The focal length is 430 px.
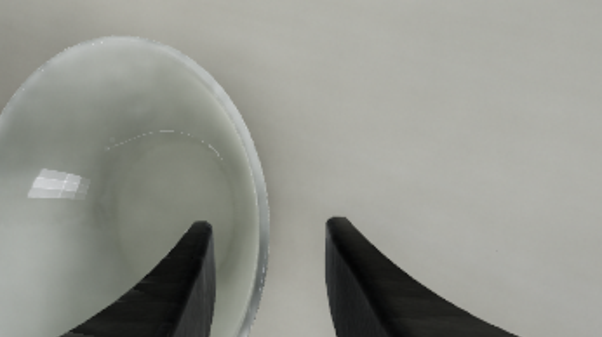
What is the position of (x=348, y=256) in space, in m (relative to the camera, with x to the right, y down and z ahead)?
(0.010, 0.019, 0.102)

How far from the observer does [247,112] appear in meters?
0.183

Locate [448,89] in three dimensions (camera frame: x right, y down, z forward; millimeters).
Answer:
(52, -29, 158)

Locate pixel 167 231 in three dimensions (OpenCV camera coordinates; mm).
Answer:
(-60, 28, 188)

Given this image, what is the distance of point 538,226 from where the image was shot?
0.150m

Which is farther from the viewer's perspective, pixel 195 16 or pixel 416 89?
pixel 195 16

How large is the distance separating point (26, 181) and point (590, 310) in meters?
0.212

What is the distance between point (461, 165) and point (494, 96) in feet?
0.087

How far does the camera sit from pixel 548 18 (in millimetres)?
148

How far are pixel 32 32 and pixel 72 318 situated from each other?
0.540 feet

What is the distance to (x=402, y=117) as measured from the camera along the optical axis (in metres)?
0.163

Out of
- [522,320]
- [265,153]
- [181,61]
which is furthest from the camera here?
[265,153]

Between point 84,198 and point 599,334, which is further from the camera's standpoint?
point 84,198

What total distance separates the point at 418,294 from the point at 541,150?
90 millimetres

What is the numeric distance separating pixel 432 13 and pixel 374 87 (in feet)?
0.113

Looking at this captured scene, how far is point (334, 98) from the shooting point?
0.171m

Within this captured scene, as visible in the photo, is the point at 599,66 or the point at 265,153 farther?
the point at 265,153

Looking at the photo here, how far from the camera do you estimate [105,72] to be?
6.24 inches

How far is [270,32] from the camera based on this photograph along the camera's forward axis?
0.591 ft

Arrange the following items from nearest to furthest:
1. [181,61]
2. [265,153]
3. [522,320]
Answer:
[181,61] → [522,320] → [265,153]

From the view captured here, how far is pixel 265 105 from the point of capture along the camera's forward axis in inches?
7.11

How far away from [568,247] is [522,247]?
1.2 cm

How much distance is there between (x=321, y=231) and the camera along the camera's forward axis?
172mm
